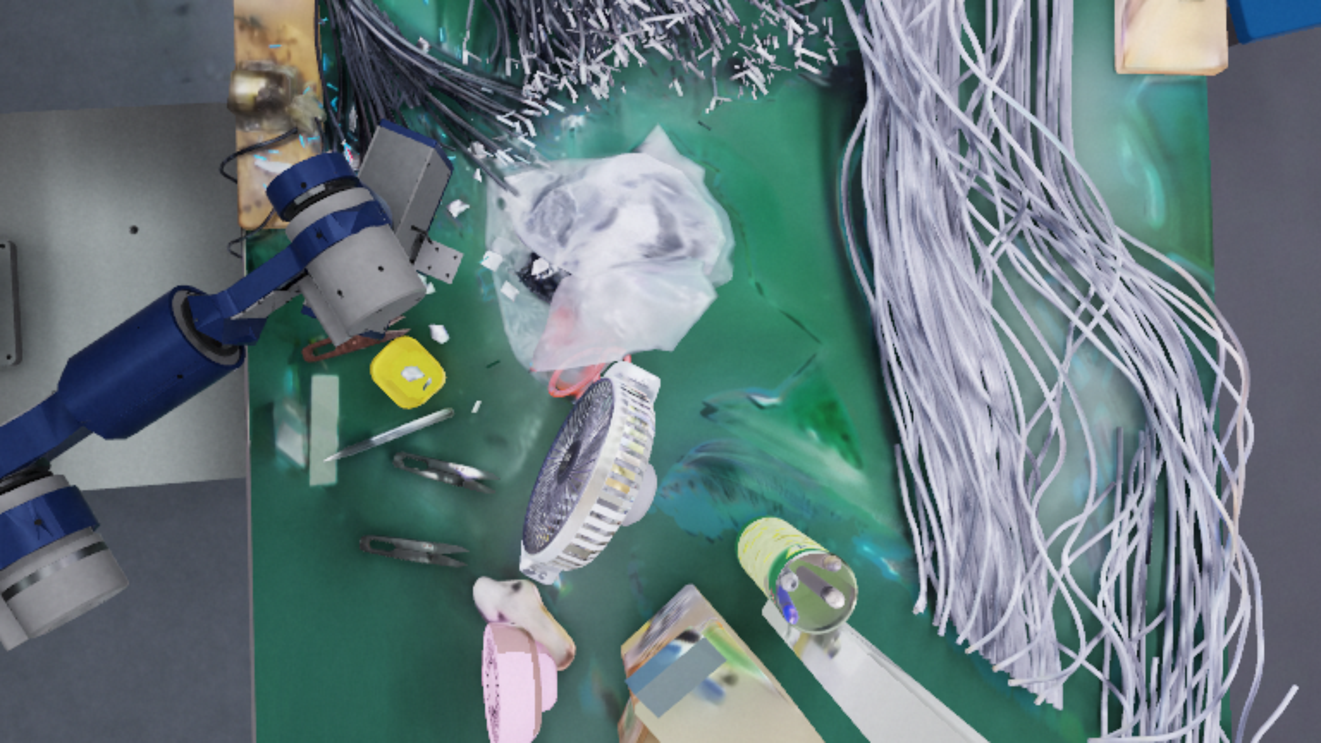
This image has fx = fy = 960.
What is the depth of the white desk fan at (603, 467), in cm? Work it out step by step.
Actual size ≈ 19.8 cm
Opposite edges: (546, 584), (651, 373)
Size in the image = √((651 − 546)² + (584 − 373)²) = 236 px
Depth = focal length × actual size ÷ size in the image = 960 × 19.8 ÷ 236 = 80.5 cm
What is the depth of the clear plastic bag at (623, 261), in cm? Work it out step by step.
Actual size ≈ 24.3 cm
Opposite edges: (493, 285), (734, 242)
Size in the image = √((734 − 493)² + (285 − 242)²) = 245 px
Depth = focal length × actual size ÷ size in the image = 960 × 24.3 ÷ 245 = 95.2 cm
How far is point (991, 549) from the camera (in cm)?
94.9
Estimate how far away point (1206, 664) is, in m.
0.973
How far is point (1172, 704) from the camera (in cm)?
97.0
